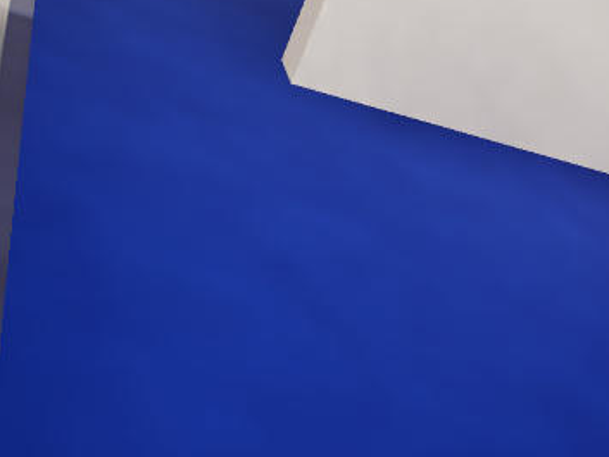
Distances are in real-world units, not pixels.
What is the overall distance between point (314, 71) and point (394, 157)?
0.056 m

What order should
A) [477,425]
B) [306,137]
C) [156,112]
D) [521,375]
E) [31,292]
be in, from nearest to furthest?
[31,292] < [477,425] < [521,375] < [156,112] < [306,137]

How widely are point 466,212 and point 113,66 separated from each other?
14.6 centimetres

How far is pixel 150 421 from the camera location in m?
0.230

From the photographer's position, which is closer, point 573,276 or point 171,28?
point 573,276

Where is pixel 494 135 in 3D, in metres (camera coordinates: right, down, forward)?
(0.087, -0.043, 0.474)

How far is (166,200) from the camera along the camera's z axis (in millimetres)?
316

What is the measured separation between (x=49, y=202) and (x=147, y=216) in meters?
0.030

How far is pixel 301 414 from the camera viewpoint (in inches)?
9.96

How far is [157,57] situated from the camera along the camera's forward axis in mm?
410

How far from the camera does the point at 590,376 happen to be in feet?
1.063

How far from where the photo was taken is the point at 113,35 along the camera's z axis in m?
0.412

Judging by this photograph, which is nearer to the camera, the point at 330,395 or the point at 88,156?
the point at 330,395

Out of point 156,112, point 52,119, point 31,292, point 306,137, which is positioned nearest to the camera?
point 31,292

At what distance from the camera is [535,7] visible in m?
0.442

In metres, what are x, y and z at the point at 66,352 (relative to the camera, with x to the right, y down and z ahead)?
(-0.056, 0.029, 0.239)

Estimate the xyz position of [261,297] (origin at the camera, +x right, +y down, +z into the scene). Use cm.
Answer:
(-1.2, 2.0, 29.1)

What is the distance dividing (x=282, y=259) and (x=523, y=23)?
193 mm

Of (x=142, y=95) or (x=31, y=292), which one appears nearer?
(x=31, y=292)

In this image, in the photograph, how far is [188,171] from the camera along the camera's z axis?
1.109 ft

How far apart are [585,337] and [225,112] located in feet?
0.505

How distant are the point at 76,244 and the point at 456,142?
223 millimetres

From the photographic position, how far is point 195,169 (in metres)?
0.341
